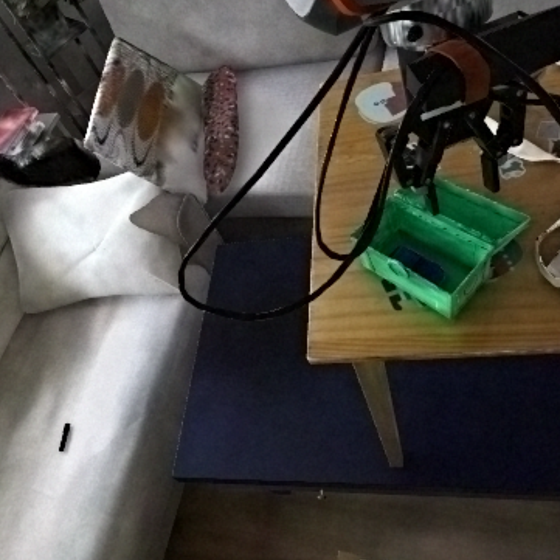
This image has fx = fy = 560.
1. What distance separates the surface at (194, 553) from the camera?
150.8 centimetres
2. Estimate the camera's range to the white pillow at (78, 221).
154.6 centimetres
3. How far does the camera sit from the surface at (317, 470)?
110.6 centimetres
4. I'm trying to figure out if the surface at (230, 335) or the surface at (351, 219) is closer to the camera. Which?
the surface at (351, 219)
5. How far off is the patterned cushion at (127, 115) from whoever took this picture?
148.8 centimetres
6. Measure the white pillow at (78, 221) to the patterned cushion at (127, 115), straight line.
32.4 centimetres
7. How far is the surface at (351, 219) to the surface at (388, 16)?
48.2 centimetres
